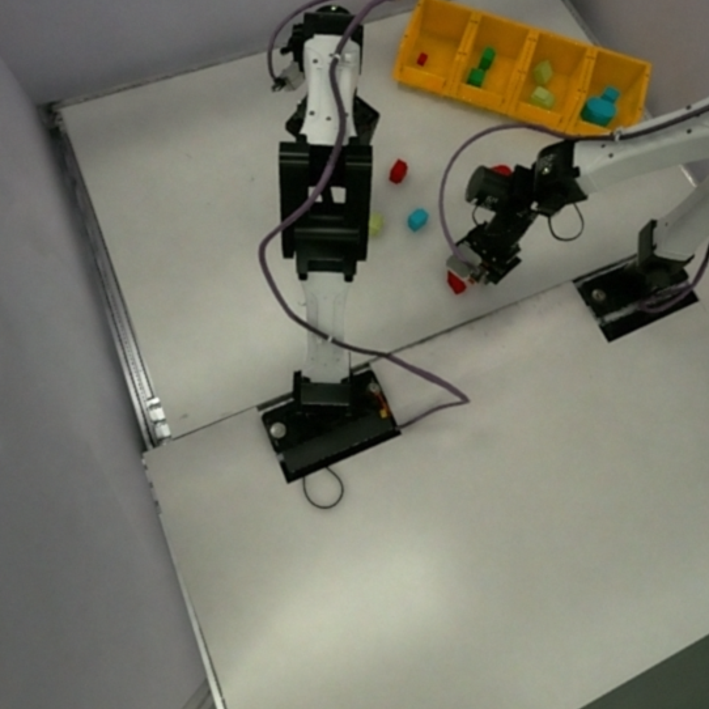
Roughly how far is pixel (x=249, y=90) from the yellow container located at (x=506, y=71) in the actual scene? 54.4 centimeters
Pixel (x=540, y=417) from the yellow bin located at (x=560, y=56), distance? 75.5 centimeters
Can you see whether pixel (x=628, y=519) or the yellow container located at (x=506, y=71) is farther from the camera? the yellow container located at (x=506, y=71)
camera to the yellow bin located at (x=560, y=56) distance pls 106.6 centimeters
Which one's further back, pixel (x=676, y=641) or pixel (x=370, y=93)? pixel (x=370, y=93)
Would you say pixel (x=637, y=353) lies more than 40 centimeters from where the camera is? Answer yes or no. yes
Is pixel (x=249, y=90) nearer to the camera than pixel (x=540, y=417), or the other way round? pixel (x=540, y=417)
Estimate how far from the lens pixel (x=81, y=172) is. 98.7 centimeters
